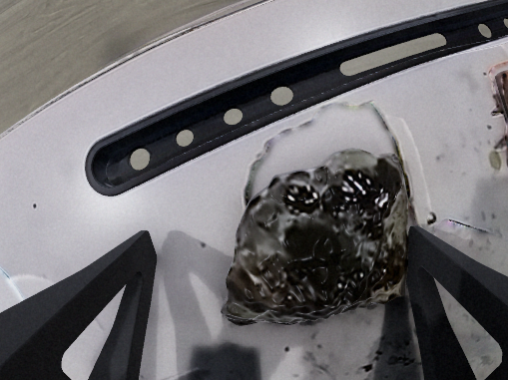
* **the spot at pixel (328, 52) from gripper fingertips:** 0.08 m.
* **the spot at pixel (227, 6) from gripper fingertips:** 0.38 m.
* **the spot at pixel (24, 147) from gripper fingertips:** 0.12 m.
